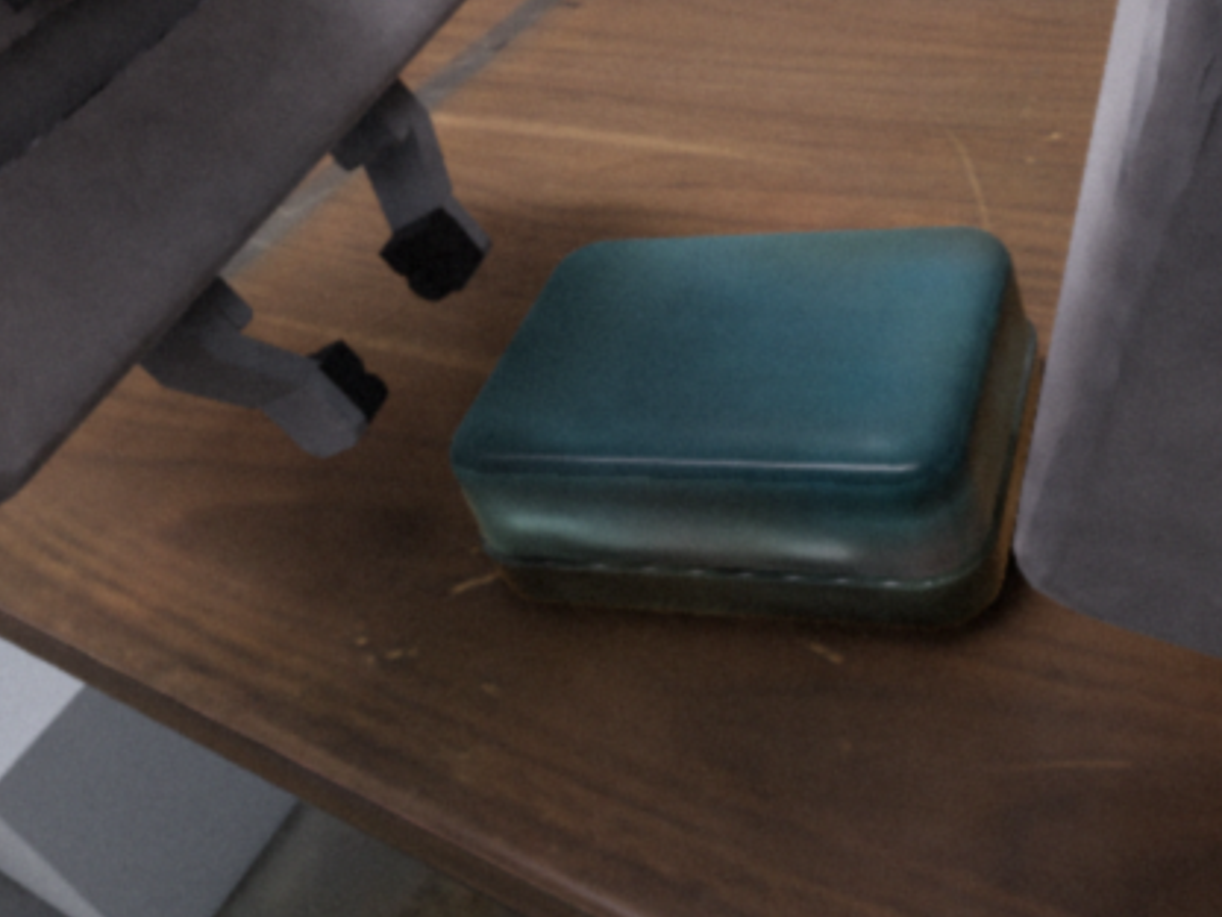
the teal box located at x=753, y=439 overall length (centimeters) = 11.2
